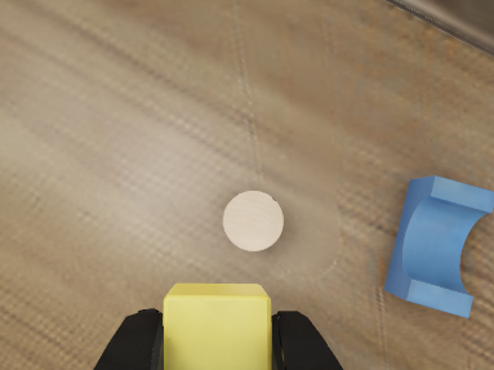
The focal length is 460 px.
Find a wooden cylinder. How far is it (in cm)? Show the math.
Position in the image: (247, 223)
Edge pixels: (232, 199), (275, 242)
Size in the image = √((275 - 232)² + (242 - 199)²) = 61 px
Real size ≈ 2.8 cm
Depth = focal length · real size / size in the image = 460 · 2.8 / 61 = 21.1 cm
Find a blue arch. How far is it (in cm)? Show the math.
Position in the image: (412, 266)
Edge pixels: (425, 306), (455, 180)
Size in the image = √((455 - 425)² + (306 - 180)²) = 130 px
Real size ≈ 6.0 cm
Depth = focal length · real size / size in the image = 460 · 6.0 / 130 = 21.2 cm
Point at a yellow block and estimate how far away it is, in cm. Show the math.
Position in the image: (235, 325)
Edge pixels: (164, 342), (270, 342)
Size in the image = 270 - 164 = 106 px
Real size ≈ 3.0 cm
Depth = focal length · real size / size in the image = 460 · 3.0 / 106 = 13.0 cm
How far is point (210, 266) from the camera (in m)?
0.244
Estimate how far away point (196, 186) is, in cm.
24.8
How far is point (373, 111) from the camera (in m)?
0.252
